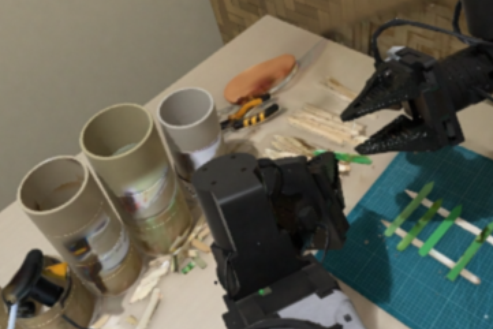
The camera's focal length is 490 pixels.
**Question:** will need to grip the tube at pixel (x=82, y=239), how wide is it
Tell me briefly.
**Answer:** About 83 mm, judging by the image.

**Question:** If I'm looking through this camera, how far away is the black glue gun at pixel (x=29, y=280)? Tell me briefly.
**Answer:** Depth: 602 mm.

